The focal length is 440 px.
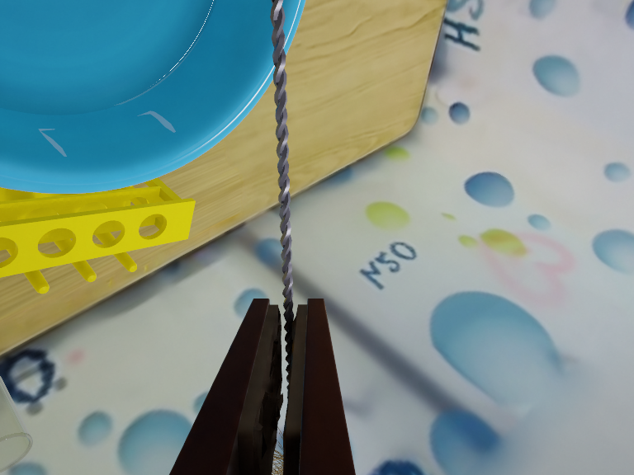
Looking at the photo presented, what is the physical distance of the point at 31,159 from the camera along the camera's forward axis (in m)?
0.239

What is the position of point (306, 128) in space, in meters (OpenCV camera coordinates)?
(-0.012, -0.127, 0.510)

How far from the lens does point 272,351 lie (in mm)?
76

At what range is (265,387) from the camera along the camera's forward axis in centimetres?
6.6

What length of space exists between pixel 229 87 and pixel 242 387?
0.286 meters

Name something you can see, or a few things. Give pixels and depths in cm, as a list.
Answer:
- tube brush (278,54): 6.5 cm

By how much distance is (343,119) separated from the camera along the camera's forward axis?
0.551m

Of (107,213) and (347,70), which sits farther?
(347,70)

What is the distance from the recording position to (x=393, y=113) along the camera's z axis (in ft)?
2.063

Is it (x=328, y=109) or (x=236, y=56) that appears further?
(x=328, y=109)

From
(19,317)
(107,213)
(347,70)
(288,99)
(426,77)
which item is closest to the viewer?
(107,213)

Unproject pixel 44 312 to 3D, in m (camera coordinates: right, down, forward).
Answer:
(-0.243, 0.067, 0.391)

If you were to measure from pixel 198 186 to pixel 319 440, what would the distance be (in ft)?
1.350

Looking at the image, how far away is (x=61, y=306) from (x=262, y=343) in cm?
39.5

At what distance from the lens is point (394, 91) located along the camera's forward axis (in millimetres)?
600

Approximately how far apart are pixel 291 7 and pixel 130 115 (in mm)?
135

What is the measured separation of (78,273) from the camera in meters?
0.393

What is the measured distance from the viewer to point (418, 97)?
0.655 metres
